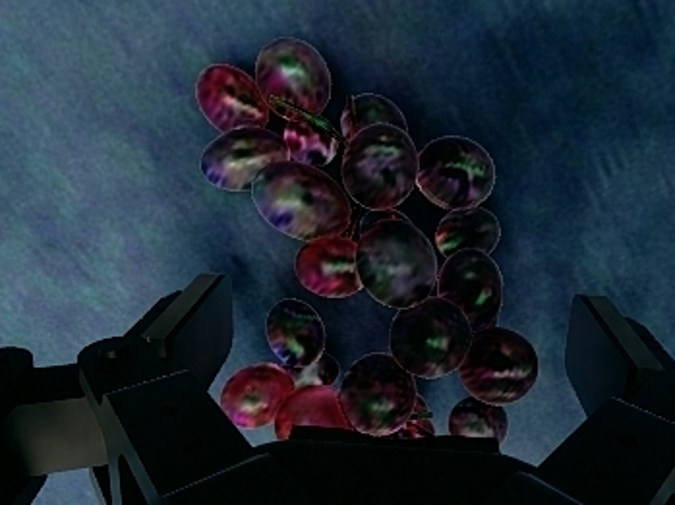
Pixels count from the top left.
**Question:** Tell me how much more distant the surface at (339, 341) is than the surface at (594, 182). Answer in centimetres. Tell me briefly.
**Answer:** Around 2.5 cm deeper.

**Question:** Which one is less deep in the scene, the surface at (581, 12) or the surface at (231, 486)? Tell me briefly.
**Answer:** Pretty sure it's the surface at (231, 486).

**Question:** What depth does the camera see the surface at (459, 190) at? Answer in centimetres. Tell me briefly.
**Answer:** Looks like 12.8 cm.

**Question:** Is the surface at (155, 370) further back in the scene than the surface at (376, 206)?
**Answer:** No.

